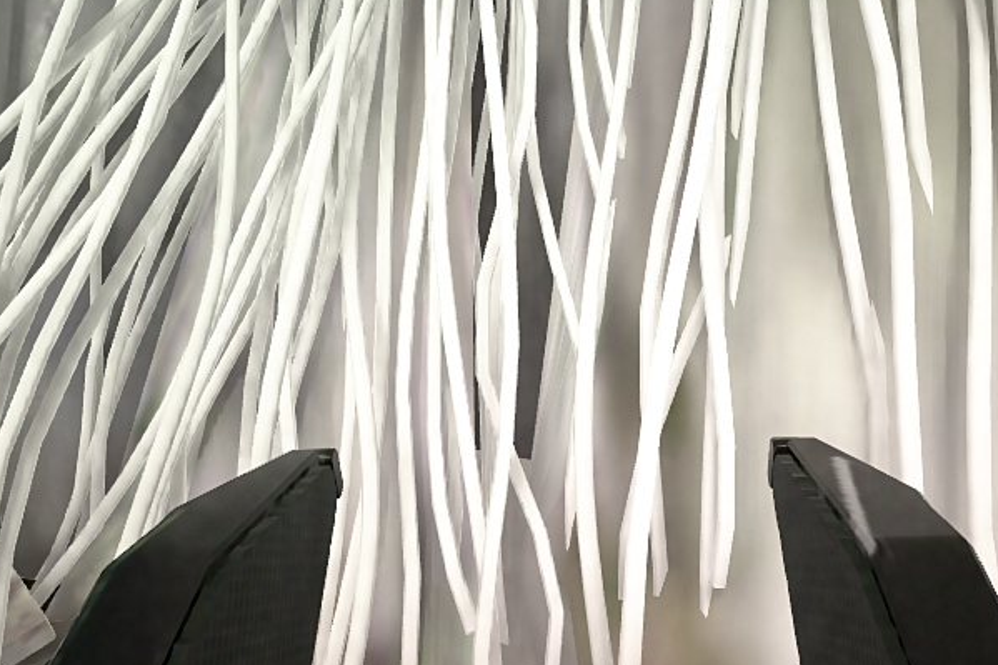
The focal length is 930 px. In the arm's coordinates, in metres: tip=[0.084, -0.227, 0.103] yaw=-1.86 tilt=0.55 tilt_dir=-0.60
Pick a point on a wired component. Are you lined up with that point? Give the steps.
Wired component: at (598, 625)
Spot straight below the gripper: (482, 385)
Gap right in the picture ≈ 0.012 m
Gap up in the picture ≈ -0.031 m
Picture right, in the arm's axes = (cos(yaw), sin(yaw)) = (cos(-1.86), sin(-1.86)) = (-0.285, -0.958)
Picture up, in the arm's axes = (-sin(yaw), cos(yaw)) = (0.958, -0.285)
Move = gap right × picture right + gap up × picture up = 0.012 × (-0.285, -0.958) + (-0.031) × (0.958, -0.285) = (-0.033, -0.003) m
Goal = tip + move = (0.084, -0.227) + (-0.033, -0.003) = (0.051, -0.230) m
Distance to move = √((-0.033)² + (-0.003)²) = 0.033 m
Lined up (within 0.02 m)? 0.033 ≥ 0.02, so no
